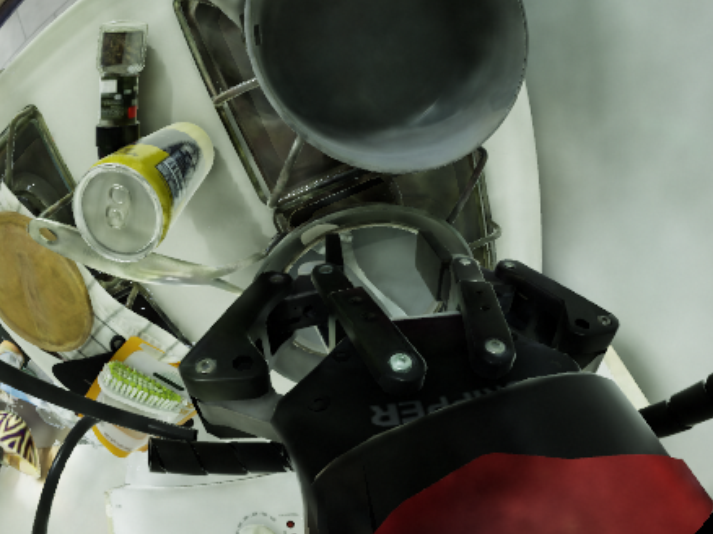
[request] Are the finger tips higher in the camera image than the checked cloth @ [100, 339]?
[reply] yes
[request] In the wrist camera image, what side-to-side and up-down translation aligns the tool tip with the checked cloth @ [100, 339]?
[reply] left 28.3 cm; down 14.8 cm
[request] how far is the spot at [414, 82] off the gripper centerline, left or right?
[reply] right 4.6 cm
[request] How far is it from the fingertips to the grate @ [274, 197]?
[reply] 11.8 cm
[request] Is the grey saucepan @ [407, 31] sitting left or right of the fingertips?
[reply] right
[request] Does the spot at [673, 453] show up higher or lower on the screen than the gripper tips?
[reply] lower
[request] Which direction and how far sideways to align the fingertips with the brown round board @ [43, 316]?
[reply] left 34.6 cm
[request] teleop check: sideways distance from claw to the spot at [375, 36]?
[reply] right 1.3 cm
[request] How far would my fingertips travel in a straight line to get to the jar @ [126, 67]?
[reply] 22.7 cm
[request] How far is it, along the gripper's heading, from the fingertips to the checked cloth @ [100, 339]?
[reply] 8.4 cm
